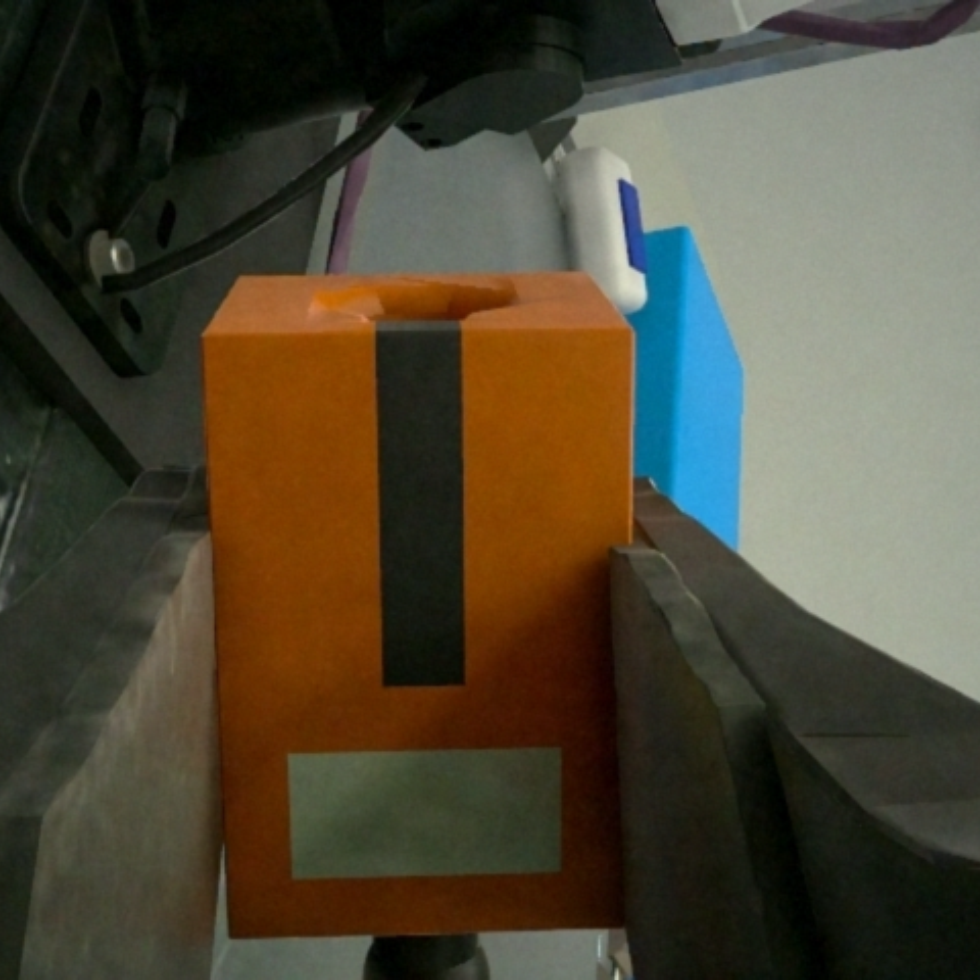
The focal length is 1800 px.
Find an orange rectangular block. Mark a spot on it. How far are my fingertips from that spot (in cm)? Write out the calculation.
Where the fingertips would meet: pixel (412, 458), depth ≈ 14.1 cm
Orange rectangular block: pixel (439, 727), depth ≈ 13.1 cm
Forward = object depth - fingertip depth = 13.1 - 14.1 = -1.0 cm
Right of the fingertips ≈ 0.2 cm
Down from the fingertips ≈ 2.0 cm
Straight-line distance = sqrt(forward^2 + right^2 + down^2) = sqrt((-1.0)^2 + 0.2^2 + 2.0^2) = 2.2 cm
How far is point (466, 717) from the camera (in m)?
0.13
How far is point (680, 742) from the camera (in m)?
0.11
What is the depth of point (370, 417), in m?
0.12
